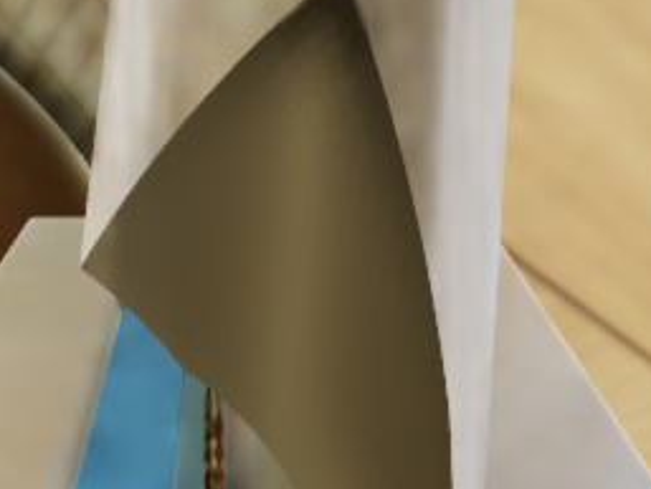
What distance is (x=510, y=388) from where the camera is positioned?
0.193ft

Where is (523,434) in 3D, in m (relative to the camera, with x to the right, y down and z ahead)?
(0.007, 0.006, 0.054)

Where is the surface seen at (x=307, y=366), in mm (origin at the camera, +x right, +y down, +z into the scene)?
(0, 1, 18)

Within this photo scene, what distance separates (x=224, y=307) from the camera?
1.8 cm

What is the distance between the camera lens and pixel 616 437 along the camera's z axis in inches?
2.14

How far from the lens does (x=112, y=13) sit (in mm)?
19

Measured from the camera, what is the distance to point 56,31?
0.565 ft

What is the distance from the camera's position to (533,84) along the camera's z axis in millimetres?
230

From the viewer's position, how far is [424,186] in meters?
0.018

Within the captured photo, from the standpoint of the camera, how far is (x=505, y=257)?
76 mm

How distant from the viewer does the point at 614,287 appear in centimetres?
26.5

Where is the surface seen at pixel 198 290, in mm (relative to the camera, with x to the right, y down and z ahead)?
(-1, 1, 18)
